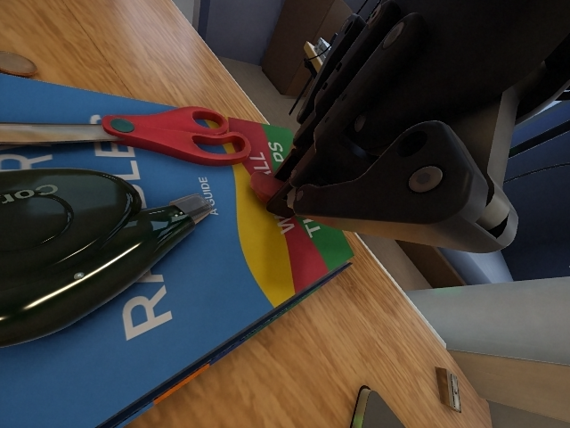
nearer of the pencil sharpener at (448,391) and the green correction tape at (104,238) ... green correction tape
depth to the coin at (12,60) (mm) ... 110
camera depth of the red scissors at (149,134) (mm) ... 93
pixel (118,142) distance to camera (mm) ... 89
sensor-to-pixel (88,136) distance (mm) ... 80
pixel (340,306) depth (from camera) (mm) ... 162
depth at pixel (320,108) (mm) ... 86
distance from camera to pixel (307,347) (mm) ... 129
